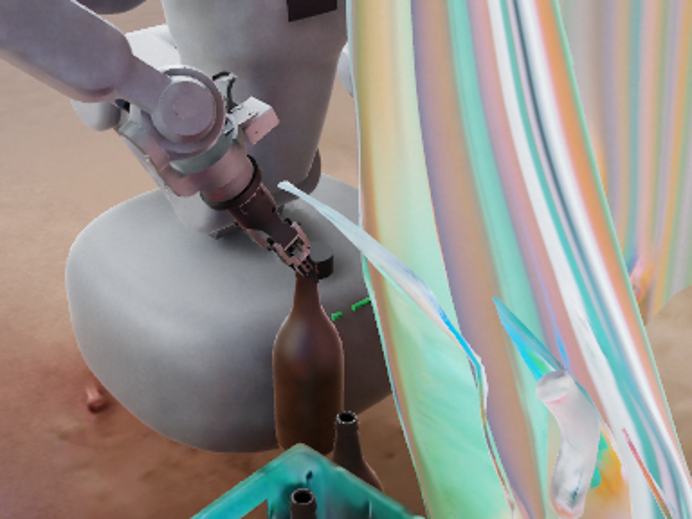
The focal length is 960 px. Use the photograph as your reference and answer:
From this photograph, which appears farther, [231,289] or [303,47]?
[231,289]

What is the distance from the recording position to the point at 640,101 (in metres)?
1.119

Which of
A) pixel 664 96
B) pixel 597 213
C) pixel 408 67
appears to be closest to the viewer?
pixel 597 213

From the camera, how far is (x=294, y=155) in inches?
53.91

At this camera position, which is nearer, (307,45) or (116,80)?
(116,80)

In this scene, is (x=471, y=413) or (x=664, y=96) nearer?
(x=471, y=413)

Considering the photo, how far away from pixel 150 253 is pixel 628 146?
0.730 meters

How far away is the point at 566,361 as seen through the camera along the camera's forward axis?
690mm

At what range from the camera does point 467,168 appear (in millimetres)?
625

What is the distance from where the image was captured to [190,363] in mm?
1312

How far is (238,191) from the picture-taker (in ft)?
3.310

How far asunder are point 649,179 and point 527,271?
0.602 m

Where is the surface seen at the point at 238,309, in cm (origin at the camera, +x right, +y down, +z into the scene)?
(-15.1, 7.0, 133.8)

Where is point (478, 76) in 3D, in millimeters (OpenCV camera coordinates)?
(81, -111, 584)

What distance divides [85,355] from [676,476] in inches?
41.54

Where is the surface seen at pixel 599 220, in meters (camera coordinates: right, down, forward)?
(0.142, -0.022, 0.539)

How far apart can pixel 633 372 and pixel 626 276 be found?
0.366 feet

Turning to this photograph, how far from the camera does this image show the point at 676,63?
1.178 metres

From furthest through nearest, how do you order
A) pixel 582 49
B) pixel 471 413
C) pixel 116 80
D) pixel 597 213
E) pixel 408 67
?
pixel 582 49 > pixel 116 80 > pixel 471 413 > pixel 408 67 > pixel 597 213

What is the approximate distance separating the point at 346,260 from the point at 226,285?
0.189m

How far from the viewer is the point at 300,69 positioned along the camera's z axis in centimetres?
125.6

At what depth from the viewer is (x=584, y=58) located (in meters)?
0.981

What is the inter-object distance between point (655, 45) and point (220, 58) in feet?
1.730
